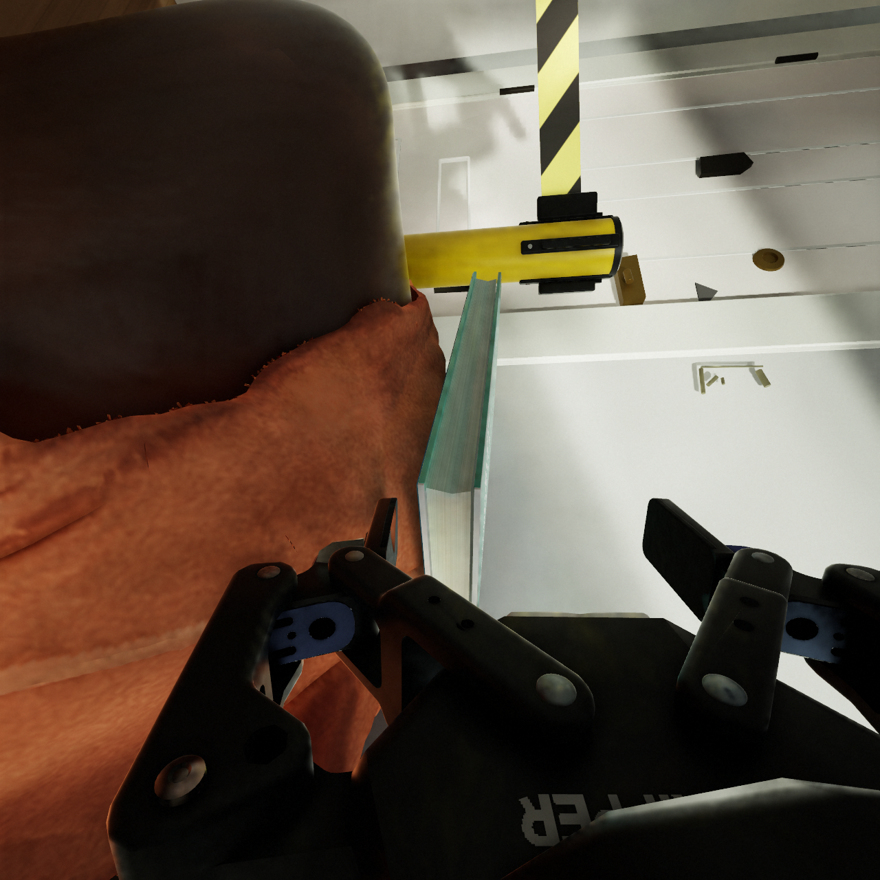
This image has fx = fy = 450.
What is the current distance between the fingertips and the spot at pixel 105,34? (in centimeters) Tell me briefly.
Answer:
Around 22.3 cm to the spot at pixel 105,34.
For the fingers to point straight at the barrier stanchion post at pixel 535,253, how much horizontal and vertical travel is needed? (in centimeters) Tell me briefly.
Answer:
Roughly 8.3 cm right and 13.1 cm up.
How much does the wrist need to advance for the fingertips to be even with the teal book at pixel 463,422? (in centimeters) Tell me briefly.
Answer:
2.5 cm or so.
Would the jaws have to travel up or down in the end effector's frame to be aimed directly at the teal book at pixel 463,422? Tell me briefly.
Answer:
Shift up.
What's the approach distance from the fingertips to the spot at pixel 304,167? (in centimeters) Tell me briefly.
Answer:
The spot at pixel 304,167 is 4.1 cm ahead.
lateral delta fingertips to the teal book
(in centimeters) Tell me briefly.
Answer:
For the teal book: 1.9 cm left.
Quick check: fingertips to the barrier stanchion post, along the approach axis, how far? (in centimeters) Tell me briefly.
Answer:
Roughly 38.9 cm.
